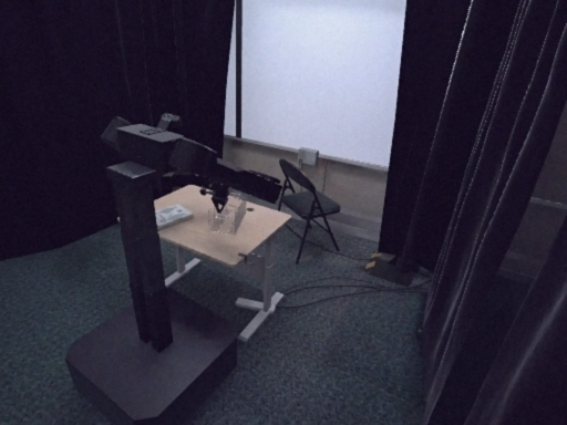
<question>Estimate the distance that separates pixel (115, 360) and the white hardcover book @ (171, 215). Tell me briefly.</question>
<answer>About 0.75 m apart.</answer>
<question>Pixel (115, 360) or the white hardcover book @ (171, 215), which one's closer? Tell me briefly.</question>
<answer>Should be pixel (115, 360).</answer>
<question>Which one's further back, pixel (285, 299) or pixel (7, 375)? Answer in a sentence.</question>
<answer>Pixel (285, 299) lies farther out.</answer>
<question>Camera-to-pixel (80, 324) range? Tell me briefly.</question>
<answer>2.01 m or so.</answer>
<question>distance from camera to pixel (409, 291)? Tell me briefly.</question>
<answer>2.45 m, roughly.</answer>
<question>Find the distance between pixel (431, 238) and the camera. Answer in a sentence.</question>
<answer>I'd estimate 2.52 m.</answer>
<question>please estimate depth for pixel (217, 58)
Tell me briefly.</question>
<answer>2.74 m, roughly.</answer>
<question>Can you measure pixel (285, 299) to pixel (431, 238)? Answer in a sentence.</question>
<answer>They're about 1.18 m apart.</answer>
